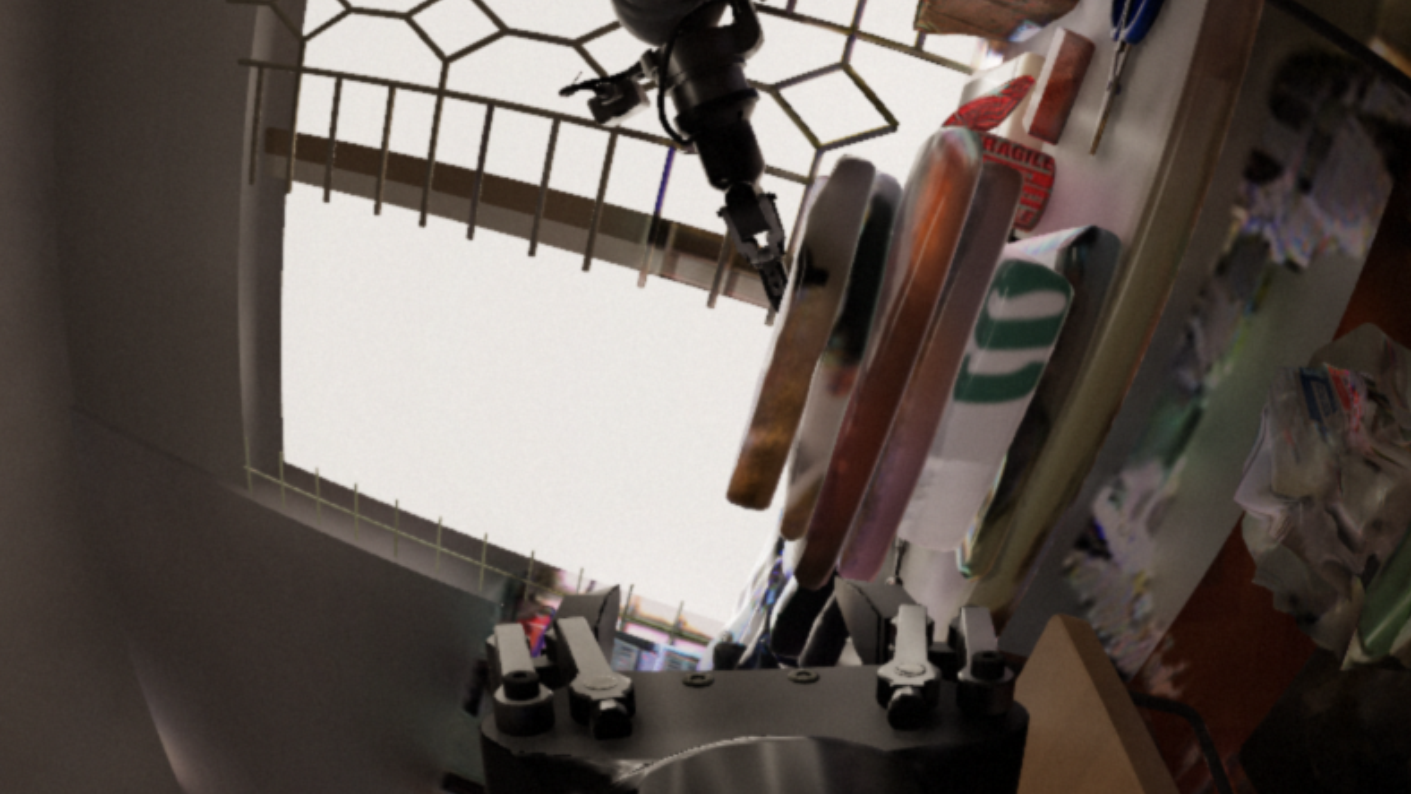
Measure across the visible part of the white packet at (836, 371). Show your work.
Physical size ≈ 22.6 cm
Edge pixels: (784, 539), (896, 178)
Size in the image = √((896 - 784)² + (539 - 178)²) = 378 px
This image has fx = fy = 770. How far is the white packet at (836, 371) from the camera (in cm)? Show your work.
Distance from the camera = focal length × physical size / size in the image = 770 × 22.6 / 378 = 46.0 cm
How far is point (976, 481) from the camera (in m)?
0.43
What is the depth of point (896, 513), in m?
0.44
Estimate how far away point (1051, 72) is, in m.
0.52
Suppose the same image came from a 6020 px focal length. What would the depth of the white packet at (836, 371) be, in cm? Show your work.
Distance from the camera = focal length × physical size / size in the image = 6020 × 22.6 / 378 = 359.9 cm
